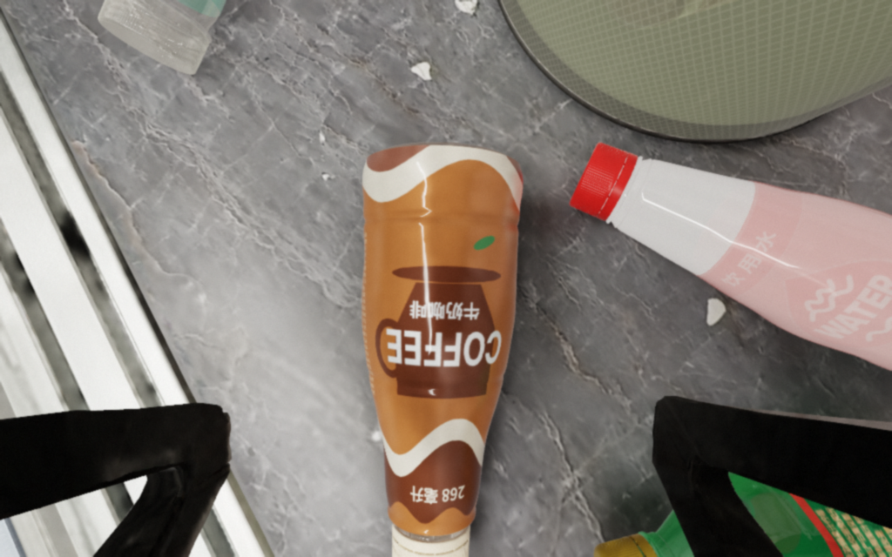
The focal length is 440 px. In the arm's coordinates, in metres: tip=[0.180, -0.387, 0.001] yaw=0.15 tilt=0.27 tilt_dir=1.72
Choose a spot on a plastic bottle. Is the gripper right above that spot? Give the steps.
Plastic bottle: pixel (772, 253)
Going straight down, the gripper lands at: (442, 396)
Offset right in the image ≈ 0.121 m
Offset up in the image ≈ 0.050 m
Image right, in the arm's axes = (cos(yaw), sin(yaw)) = (cos(0.15), sin(0.15)) = (0.989, 0.149)
Image up, in the arm's axes = (-sin(yaw), cos(yaw)) = (-0.149, 0.989)
Move = offset right * image right + offset up * image up = 0.121 * (0.989, 0.149) + 0.050 * (-0.149, 0.989) = (0.112, 0.067) m
New position = tip + move = (0.180, -0.387) + (0.112, 0.067) = (0.292, -0.320) m
Distance to move = sqrt(0.112^2 + 0.067^2) = 0.131 m
Lined up (within 0.02 m)? 0.131 >= 0.02, so no
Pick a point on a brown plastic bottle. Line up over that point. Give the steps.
Brown plastic bottle: pixel (428, 327)
Going straight down, the gripper lands at: (442, 396)
Offset right in the image ≈ -0.004 m
Offset up in the image ≈ 0.024 m
Image right, in the arm's axes = (cos(yaw), sin(yaw)) = (cos(0.15), sin(0.15)) = (0.989, 0.149)
Image up, in the arm's axes = (-sin(yaw), cos(yaw)) = (-0.149, 0.989)
Move = offset right * image right + offset up * image up = -0.004 * (0.989, 0.149) + 0.024 * (-0.149, 0.989) = (-0.008, 0.023) m
New position = tip + move = (0.180, -0.387) + (-0.008, 0.023) = (0.172, -0.364) m
Distance to move = sqrt((-0.008)^2 + 0.023^2) = 0.024 m
Lined up before the move (within 0.02 m)? 0.024 >= 0.02, so no
